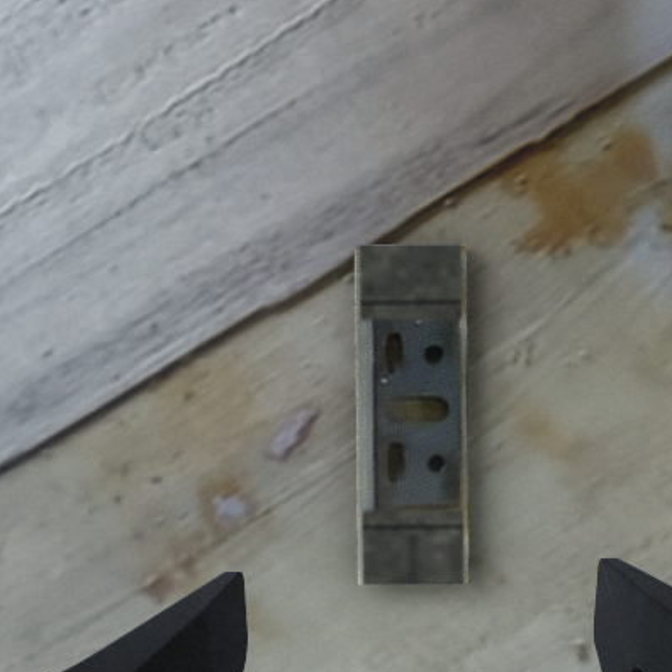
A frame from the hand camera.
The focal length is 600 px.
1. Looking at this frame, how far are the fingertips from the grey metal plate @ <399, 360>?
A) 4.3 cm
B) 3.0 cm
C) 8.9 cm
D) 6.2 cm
D
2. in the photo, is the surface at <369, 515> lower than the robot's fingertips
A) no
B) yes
A
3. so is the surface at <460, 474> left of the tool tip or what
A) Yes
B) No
B
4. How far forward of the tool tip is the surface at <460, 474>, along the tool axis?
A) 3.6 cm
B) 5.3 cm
B
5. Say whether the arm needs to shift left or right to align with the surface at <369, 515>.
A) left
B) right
A
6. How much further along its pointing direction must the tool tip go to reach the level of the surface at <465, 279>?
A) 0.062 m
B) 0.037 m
A
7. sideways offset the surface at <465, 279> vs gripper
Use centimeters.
right by 1.2 cm
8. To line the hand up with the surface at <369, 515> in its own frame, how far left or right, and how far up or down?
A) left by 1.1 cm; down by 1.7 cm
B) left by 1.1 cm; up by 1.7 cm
A
